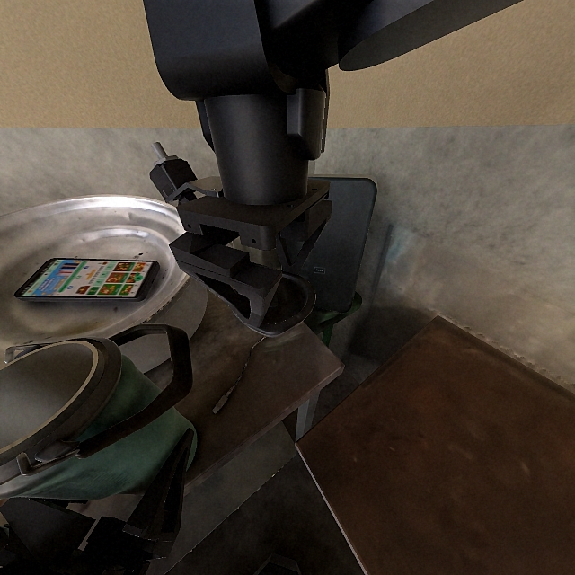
Comparing the black smartphone near (66, 284) with the surface at (506, 309), the object at greater depth is the surface at (506, 309).
From the camera's viewpoint, the closer of the surface at (184, 310) and the surface at (570, 352) is the surface at (184, 310).
In this image, the depth of the surface at (145, 82) is roughly 47.0 centimeters.
Between the surface at (57, 238) and the surface at (222, 289), the lens is nearest to the surface at (222, 289).
The surface at (114, 284) sits 28.6 centimeters from the camera.
The actual distance between the black smartphone near (66, 284) and the surface at (222, 289) is close to 31.2 centimeters.
